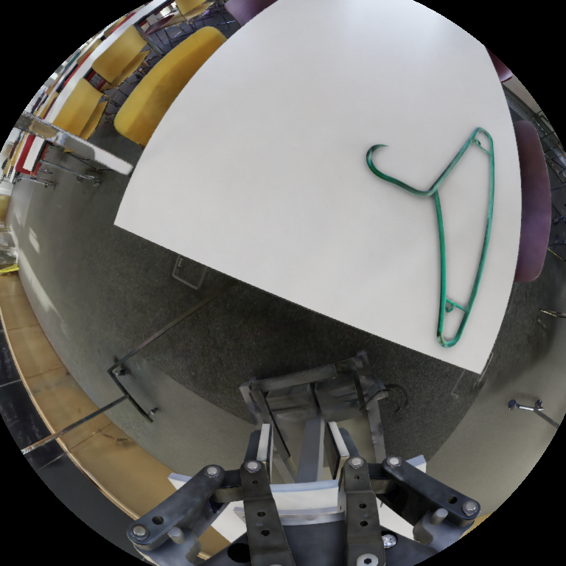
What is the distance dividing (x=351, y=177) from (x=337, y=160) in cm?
3.4

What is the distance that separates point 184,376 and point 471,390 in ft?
5.95

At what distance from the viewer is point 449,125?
0.22 metres

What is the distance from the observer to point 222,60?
0.951ft

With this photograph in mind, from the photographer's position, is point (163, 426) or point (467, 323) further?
point (163, 426)

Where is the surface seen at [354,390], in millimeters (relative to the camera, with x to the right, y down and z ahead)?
(298, 449, 789)

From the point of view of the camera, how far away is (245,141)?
11.22 inches

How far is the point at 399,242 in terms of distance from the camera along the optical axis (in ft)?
0.83

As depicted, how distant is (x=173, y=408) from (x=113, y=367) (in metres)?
0.51

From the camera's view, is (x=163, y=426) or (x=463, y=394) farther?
(x=163, y=426)

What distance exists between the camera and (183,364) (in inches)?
45.03

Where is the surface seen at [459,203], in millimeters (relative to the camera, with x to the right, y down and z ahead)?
(268, -120, 233)

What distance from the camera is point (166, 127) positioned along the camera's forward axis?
312 mm

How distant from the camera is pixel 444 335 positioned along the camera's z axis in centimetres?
24.4

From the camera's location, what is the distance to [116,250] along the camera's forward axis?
122.5cm

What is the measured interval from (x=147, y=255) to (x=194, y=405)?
1008 millimetres

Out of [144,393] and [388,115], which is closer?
[388,115]
